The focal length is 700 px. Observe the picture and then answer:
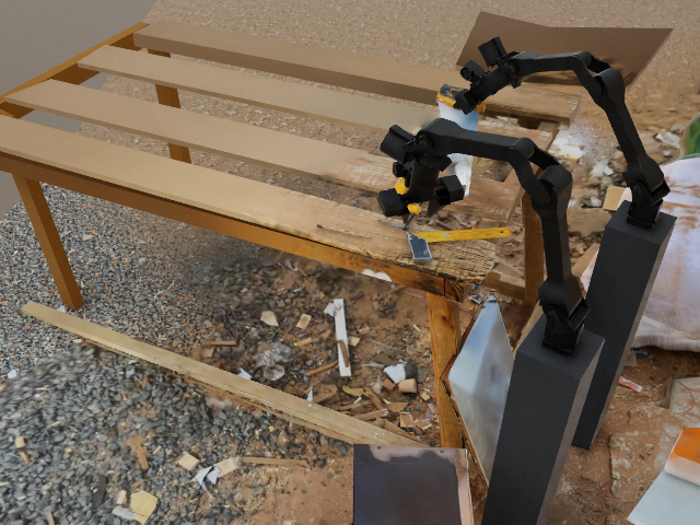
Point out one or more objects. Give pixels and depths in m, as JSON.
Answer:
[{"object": "light wooden plank", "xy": [135, 345], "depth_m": 2.649}, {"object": "pale yellow offcut", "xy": [140, 500], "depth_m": 2.214}]

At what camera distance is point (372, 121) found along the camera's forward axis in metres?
2.223

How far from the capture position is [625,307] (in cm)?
189.2

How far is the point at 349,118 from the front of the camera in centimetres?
224.2

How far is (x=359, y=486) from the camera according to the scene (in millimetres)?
1584

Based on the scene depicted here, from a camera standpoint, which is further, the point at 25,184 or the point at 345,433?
the point at 25,184

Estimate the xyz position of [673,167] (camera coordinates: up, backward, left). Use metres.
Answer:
(0.371, -2.739, -1.269)

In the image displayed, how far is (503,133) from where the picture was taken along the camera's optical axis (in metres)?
2.139

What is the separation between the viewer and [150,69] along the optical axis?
2.540 metres

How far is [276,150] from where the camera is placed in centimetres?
210.3

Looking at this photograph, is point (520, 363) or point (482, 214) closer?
point (520, 363)

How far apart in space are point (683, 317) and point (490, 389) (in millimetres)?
795

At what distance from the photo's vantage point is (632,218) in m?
1.782

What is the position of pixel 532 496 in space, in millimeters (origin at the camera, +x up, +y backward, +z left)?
(-577, -1723, -450)

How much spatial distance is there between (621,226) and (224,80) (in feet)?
4.705

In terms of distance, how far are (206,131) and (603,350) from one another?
137.1 cm

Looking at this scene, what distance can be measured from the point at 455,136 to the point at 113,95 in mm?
1494

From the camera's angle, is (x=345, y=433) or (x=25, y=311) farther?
(x=25, y=311)
